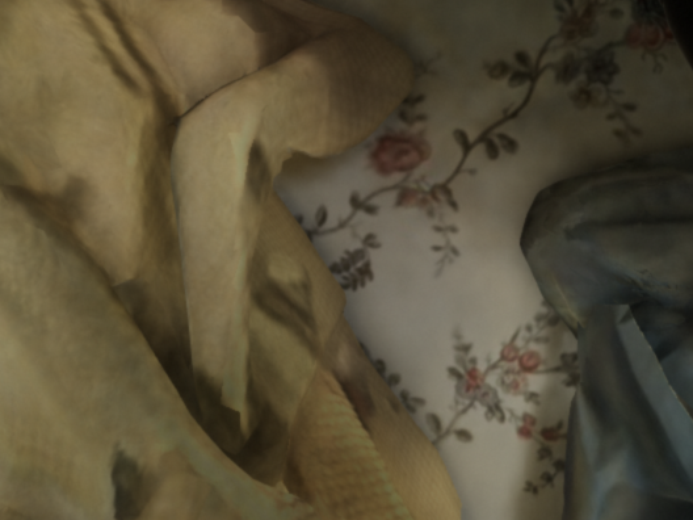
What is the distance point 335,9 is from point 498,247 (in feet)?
0.40

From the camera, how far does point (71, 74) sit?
6.55 inches

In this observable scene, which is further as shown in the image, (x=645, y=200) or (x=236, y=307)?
(x=645, y=200)

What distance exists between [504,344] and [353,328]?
0.228ft

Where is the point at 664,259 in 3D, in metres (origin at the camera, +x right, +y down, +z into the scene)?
(0.114, 0.000, 0.237)

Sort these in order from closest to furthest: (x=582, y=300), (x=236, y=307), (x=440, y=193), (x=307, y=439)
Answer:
(x=236, y=307), (x=307, y=439), (x=582, y=300), (x=440, y=193)

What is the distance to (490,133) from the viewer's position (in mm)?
278

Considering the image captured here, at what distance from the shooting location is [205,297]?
17.9cm

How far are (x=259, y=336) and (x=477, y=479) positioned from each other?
0.15 meters

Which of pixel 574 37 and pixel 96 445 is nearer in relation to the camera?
pixel 96 445

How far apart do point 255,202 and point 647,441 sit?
15.6 centimetres

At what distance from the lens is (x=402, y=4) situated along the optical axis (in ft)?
0.90

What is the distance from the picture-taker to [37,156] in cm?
16.1

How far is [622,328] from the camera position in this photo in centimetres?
22.9

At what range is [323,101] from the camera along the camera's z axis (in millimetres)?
218

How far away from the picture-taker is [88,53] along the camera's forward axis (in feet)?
0.57

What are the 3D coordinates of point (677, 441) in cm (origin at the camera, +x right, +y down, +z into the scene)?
(10.5, 5.8, 20.9)

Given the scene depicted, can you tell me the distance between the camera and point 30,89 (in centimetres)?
15.9

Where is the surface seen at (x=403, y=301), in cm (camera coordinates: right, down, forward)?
(2.6, 1.9, 30.1)

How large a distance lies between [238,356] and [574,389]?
179 millimetres

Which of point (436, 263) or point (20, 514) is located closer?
point (20, 514)

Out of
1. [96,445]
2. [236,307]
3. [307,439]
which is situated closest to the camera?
[96,445]

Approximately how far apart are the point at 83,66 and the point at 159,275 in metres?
0.06
